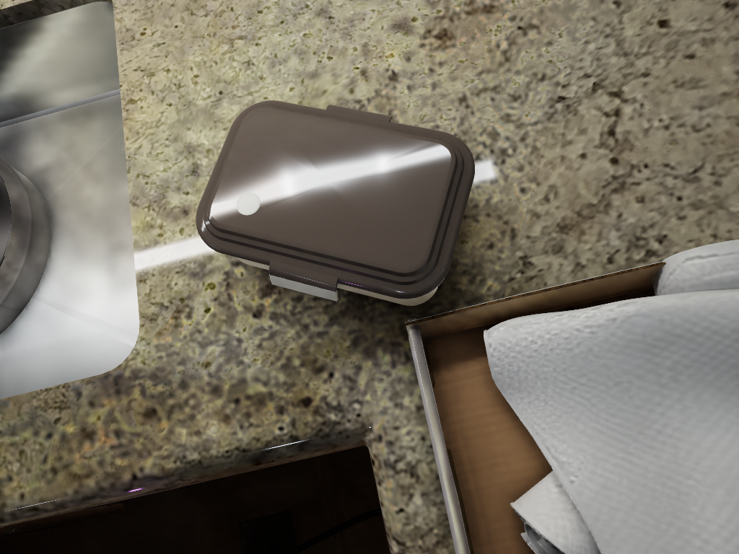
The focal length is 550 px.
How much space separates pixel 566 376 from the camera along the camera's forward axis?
0.347 metres

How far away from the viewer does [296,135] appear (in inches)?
15.28

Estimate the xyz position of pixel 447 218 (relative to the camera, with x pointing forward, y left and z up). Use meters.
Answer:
(0.360, -0.051, 0.039)

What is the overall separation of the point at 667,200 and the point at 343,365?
0.275m

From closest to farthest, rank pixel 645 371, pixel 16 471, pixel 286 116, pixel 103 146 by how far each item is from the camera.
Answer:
1. pixel 645 371
2. pixel 286 116
3. pixel 16 471
4. pixel 103 146

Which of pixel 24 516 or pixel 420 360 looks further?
pixel 24 516

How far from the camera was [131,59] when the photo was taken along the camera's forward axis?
52.8cm

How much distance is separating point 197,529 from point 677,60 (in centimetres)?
123.1

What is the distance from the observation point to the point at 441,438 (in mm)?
349

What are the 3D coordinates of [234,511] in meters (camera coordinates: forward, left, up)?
(1.212, 0.298, -0.516)

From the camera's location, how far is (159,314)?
44.3 cm

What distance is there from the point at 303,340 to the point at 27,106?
54.1 centimetres

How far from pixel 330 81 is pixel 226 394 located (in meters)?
0.283

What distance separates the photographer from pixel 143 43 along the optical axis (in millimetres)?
532

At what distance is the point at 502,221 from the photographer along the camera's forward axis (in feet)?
1.407

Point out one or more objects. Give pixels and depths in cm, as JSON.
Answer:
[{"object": "food container", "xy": [321, 200], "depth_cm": 37.0}]

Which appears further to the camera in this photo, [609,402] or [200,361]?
[200,361]

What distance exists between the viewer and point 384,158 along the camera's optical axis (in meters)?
0.373
